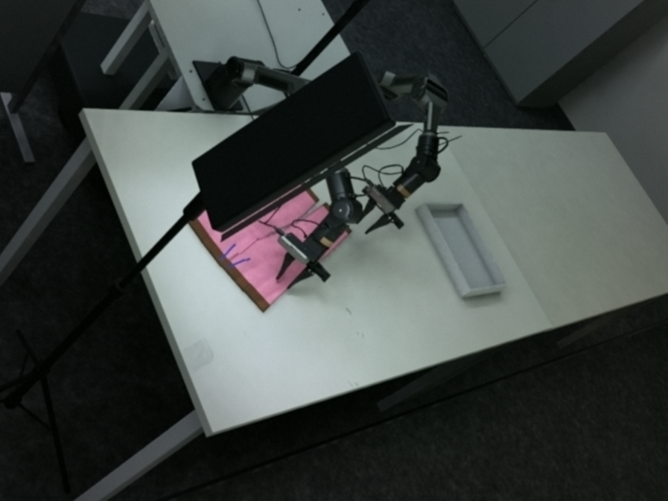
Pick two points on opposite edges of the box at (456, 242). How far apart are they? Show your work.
Real span ≈ 31.4 cm
Edges: (435, 202), (485, 293)
Span in pixels = √((485 - 435)² + (293 - 202)²) = 104 px
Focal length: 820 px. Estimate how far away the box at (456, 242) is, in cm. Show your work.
Distance = focal length · real span / span in pixels = 820 · 31.4 / 104 = 247.6 cm
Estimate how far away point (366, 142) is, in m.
1.348
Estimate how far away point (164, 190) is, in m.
1.913
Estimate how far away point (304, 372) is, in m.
1.861
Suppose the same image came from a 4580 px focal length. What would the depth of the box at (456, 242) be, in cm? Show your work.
Distance = focal length · real span / span in pixels = 4580 · 31.4 / 104 = 1382.8 cm
